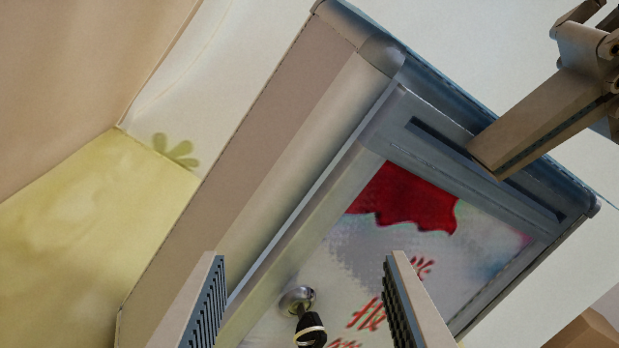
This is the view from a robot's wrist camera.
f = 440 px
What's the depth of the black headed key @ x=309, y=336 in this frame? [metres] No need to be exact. About 0.23 meters.
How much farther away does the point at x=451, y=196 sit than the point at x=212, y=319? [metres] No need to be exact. About 0.10 meters.
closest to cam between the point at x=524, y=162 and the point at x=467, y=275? The point at x=524, y=162.
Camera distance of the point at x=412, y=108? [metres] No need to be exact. About 0.19 meters.
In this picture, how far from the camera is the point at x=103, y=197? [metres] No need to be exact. About 0.45 meters.
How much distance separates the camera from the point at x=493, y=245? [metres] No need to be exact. About 0.28 meters.
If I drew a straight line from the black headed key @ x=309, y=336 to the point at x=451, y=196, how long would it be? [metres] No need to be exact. About 0.11 meters.
